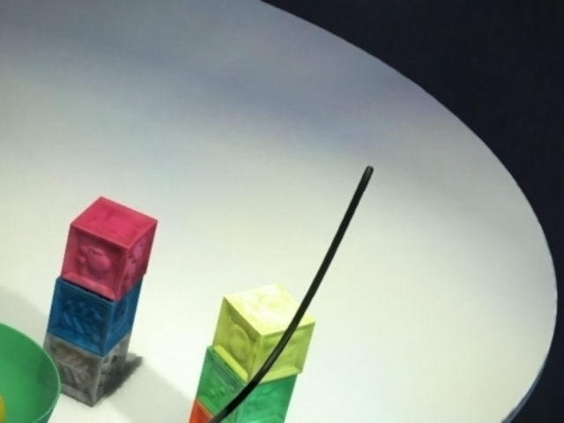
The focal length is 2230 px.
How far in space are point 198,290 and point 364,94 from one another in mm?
456

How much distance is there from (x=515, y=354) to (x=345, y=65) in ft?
1.699

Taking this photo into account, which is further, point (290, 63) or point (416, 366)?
point (290, 63)

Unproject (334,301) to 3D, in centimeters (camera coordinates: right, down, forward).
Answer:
(4.8, 8.4, 206.3)

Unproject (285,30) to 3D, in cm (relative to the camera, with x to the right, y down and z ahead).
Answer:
(0.4, -20.3, 249.6)

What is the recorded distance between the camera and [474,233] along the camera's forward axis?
2.216 meters

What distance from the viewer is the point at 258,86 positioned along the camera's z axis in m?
2.374

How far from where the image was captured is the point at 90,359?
1838mm

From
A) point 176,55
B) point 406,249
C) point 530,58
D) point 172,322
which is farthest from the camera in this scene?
point 530,58

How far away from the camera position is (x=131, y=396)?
6.169 ft

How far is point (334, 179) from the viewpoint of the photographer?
88.48 inches

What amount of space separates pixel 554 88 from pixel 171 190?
614mm

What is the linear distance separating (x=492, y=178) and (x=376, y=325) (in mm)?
331

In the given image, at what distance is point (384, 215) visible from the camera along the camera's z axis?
7.250ft

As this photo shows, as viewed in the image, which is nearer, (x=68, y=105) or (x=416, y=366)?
(x=416, y=366)

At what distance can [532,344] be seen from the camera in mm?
2074

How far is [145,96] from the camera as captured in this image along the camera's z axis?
2307 millimetres
